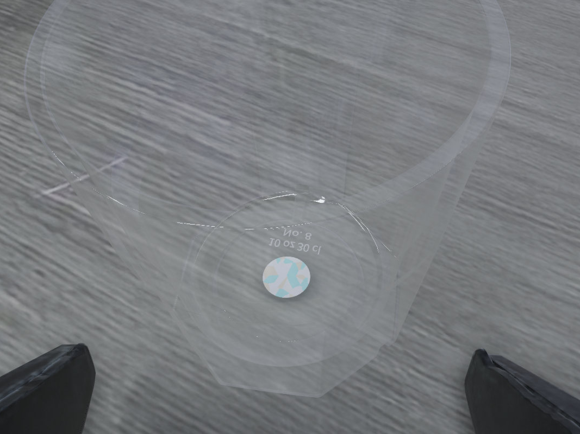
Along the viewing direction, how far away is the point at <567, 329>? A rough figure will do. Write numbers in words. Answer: Seven inches
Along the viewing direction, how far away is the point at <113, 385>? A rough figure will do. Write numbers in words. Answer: Seven inches
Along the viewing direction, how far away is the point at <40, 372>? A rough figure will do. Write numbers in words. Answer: Five inches
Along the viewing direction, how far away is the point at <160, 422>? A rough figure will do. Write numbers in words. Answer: Seven inches
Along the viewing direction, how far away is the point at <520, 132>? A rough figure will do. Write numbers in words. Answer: Nine inches
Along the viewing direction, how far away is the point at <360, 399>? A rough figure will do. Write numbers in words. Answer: Seven inches
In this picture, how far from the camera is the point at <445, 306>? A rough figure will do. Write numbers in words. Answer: Seven inches
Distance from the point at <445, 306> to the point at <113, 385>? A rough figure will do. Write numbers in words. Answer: Four inches
